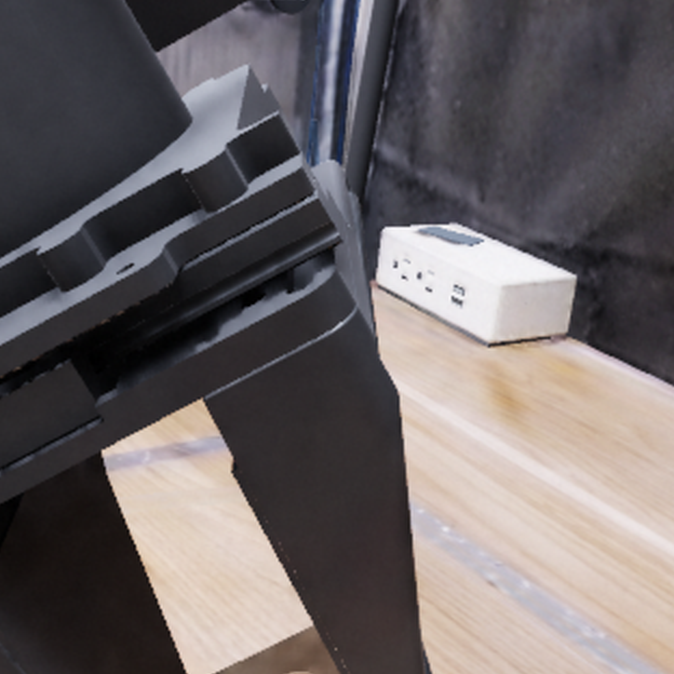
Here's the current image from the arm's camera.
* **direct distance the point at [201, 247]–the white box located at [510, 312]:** 0.766 m.
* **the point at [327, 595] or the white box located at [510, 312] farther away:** The white box located at [510, 312].
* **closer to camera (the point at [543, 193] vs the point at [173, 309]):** The point at [173, 309].
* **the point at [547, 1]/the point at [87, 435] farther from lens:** The point at [547, 1].
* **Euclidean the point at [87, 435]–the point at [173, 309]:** 0.018 m.
